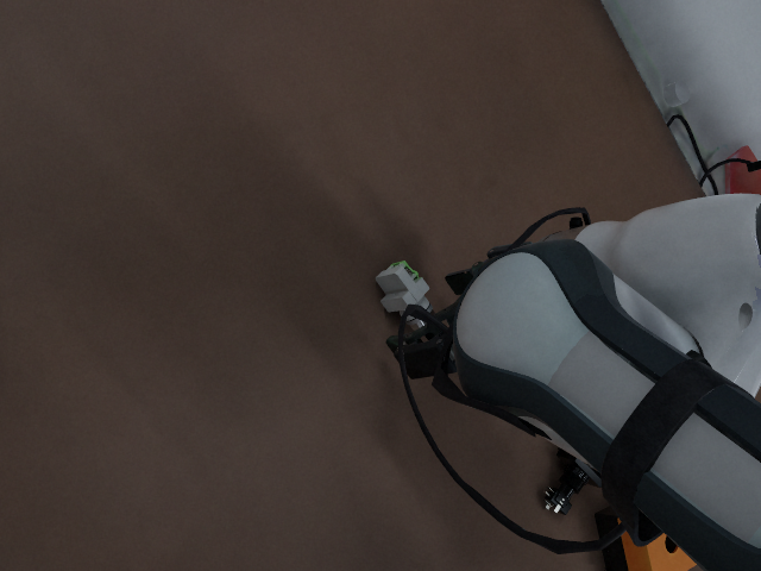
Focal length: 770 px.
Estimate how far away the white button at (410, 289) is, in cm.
73.5
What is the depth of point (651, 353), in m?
0.319
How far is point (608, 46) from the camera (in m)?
0.935
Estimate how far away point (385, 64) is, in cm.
75.1
